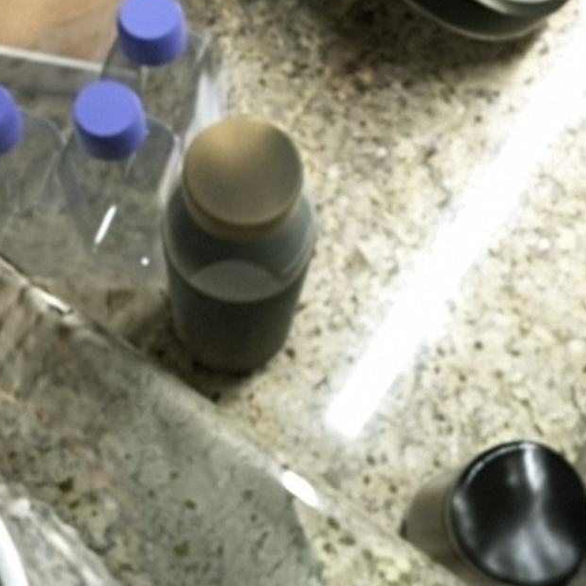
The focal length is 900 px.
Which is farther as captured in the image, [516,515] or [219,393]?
[219,393]

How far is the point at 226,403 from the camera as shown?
58.7cm

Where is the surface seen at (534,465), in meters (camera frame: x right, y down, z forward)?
(0.126, 0.090, 0.477)

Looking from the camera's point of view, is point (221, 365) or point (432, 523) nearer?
point (432, 523)

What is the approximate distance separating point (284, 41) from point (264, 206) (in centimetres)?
32.6

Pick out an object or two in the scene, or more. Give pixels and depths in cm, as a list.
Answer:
- black can (547,526): 46.7 cm

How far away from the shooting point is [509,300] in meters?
0.625

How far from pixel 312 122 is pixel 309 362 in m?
0.180

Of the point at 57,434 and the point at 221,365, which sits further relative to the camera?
the point at 221,365

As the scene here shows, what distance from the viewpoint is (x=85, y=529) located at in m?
0.444

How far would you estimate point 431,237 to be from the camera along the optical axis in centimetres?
63.4

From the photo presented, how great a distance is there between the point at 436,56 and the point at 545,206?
14.1cm

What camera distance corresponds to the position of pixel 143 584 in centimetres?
43.9

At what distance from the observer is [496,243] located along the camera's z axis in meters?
0.637

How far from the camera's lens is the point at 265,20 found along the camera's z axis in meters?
0.678

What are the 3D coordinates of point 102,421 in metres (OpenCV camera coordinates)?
(-0.099, 0.066, 0.461)

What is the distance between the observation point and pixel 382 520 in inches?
22.53

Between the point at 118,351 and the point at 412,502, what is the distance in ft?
0.701
